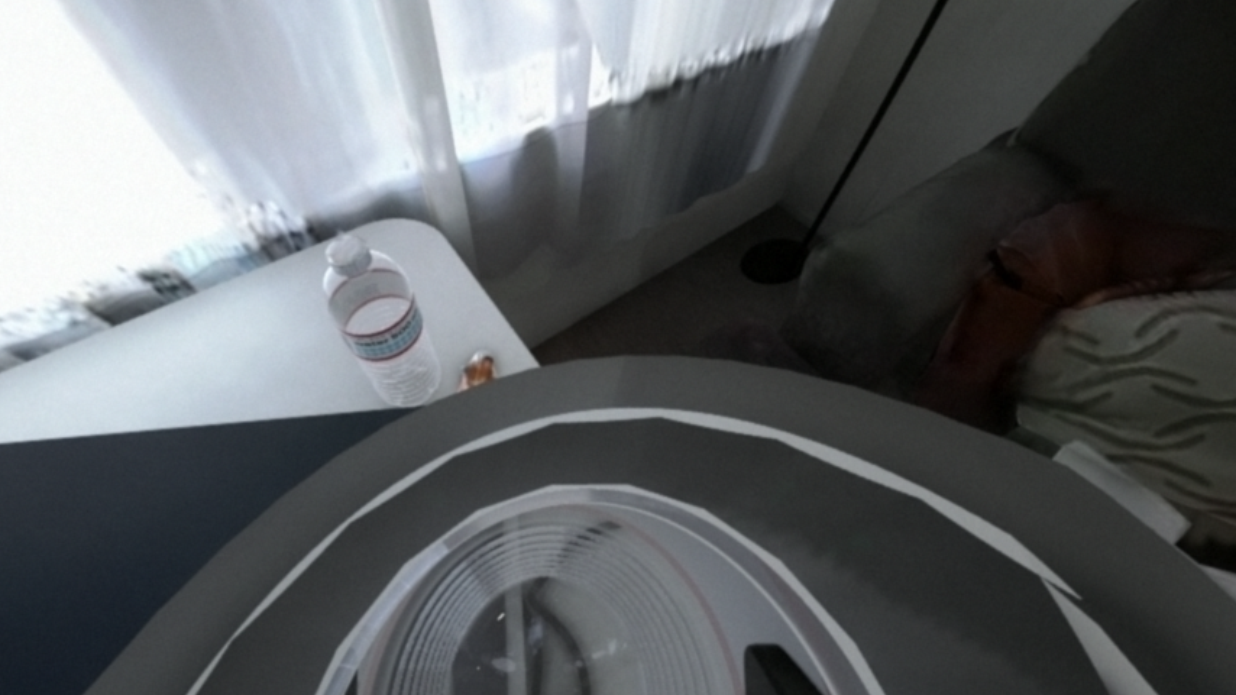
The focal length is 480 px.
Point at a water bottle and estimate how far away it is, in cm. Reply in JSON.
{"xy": [382, 322], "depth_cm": 34.8}
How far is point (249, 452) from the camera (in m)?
0.231
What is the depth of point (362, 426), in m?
0.239
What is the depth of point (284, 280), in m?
0.559
